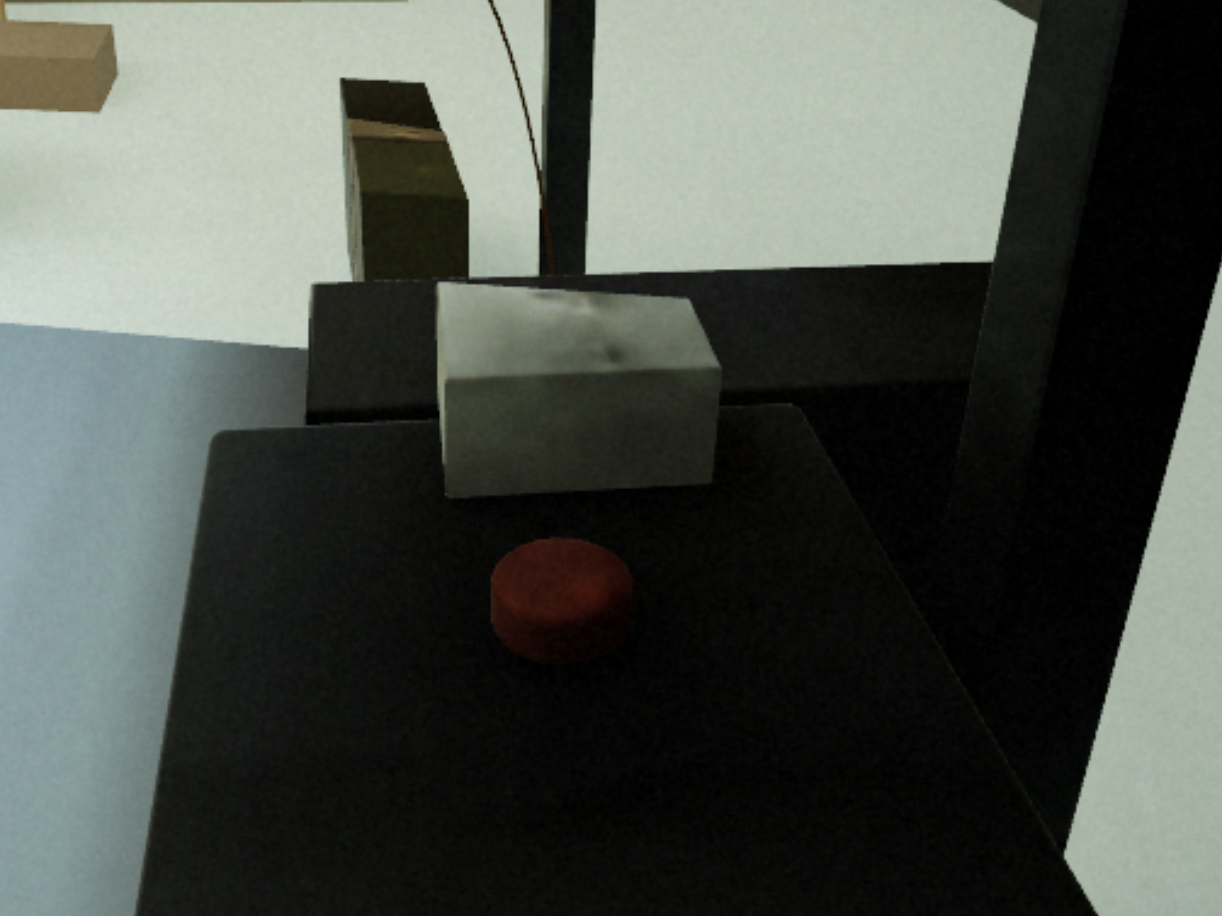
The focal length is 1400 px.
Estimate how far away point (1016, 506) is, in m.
0.455
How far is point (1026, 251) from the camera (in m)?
0.441
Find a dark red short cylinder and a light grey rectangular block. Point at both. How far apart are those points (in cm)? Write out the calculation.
Dark red short cylinder: at (562, 618), depth ≈ 45.1 cm
Light grey rectangular block: at (555, 404), depth ≈ 53.1 cm
Gap across the image ≈ 6.6 cm
Depth gap = 53.1 - 45.1 = 8.0 cm
Total distance = sqrt(gap across the image^2 + depth gap^2) = sqrt(6.6^2 + 8.0^2) = 10.4 cm
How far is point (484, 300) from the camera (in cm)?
58.0
